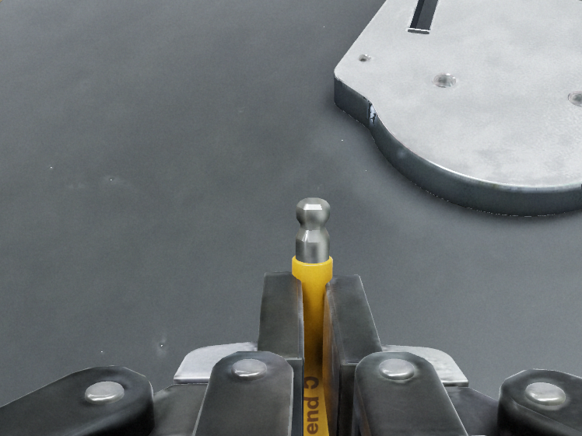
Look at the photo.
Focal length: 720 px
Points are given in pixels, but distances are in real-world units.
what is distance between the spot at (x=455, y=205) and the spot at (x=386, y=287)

6.2 cm

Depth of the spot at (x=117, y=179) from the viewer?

37.6 cm

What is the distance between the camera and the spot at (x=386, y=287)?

32.1 cm

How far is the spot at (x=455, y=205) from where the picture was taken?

35.3 cm

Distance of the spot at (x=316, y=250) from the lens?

13.2 cm

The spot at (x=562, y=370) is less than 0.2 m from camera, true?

no

